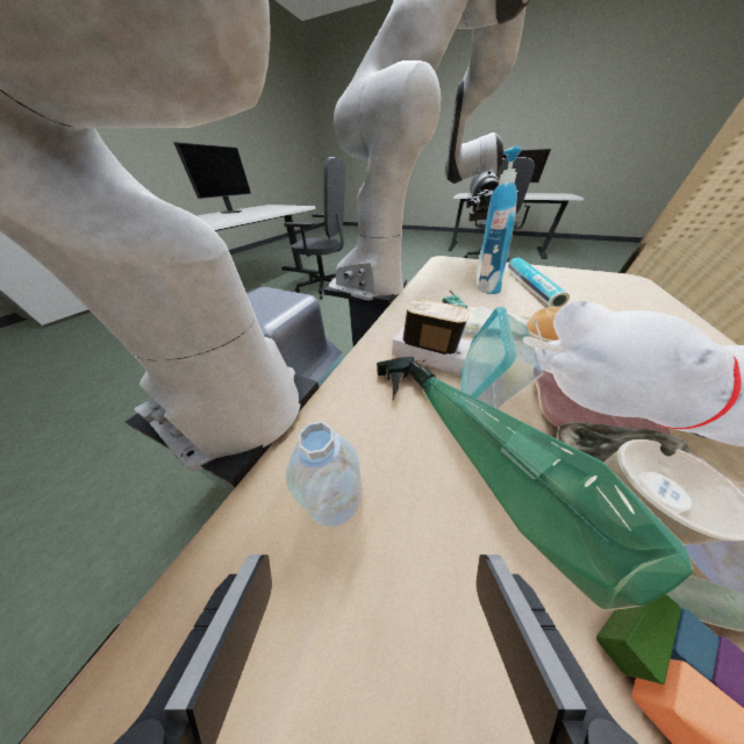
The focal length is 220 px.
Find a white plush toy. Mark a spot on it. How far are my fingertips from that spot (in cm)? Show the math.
Where the fingertips would meet: pixel (374, 554), depth: about 9.5 cm
White plush toy: pixel (623, 350), depth: about 21.9 cm
Ahead = object depth - fingertip depth = 21.9 - 9.5 = 12.4 cm
Right of the fingertips: about 25.2 cm
Down from the fingertips: about -10.2 cm
Total distance = sqrt(ahead^2 + right^2 + down^2) = sqrt(12.4^2 + 25.2^2 + (-10.2)^2) = 29.9 cm
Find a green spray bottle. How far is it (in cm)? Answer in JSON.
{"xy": [579, 539], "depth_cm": 15.6}
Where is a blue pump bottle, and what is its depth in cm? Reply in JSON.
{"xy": [496, 255], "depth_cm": 57.2}
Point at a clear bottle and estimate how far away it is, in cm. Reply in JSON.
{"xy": [322, 473], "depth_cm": 15.3}
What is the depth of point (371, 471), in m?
0.260
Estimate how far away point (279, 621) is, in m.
0.174
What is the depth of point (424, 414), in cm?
32.0
